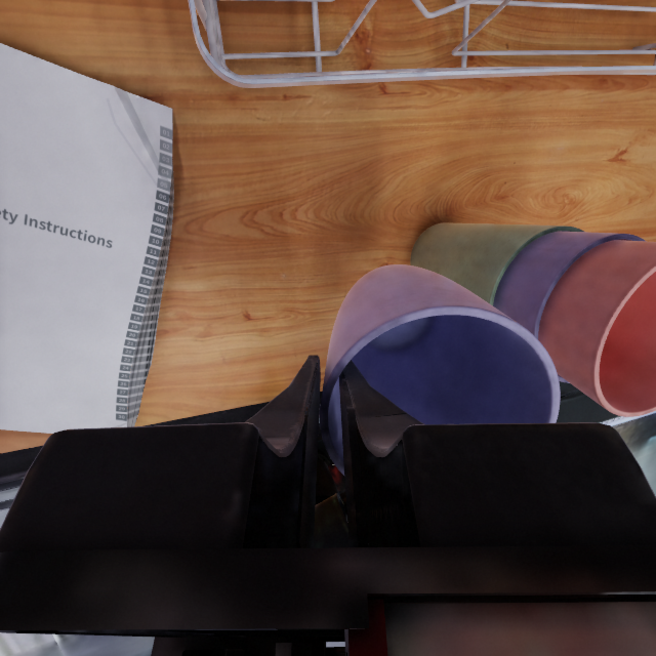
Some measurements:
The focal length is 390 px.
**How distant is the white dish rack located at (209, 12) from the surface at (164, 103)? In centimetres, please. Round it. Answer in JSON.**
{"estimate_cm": 9}

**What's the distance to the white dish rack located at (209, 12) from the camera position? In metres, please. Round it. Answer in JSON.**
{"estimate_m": 0.18}

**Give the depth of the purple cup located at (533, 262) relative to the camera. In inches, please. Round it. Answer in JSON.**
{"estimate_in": 9}

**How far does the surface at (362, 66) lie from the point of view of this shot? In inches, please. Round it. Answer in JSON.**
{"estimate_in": 11}

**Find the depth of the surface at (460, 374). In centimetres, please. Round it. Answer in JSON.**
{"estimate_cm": 19}

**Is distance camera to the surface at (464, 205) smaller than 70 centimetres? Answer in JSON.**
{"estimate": true}

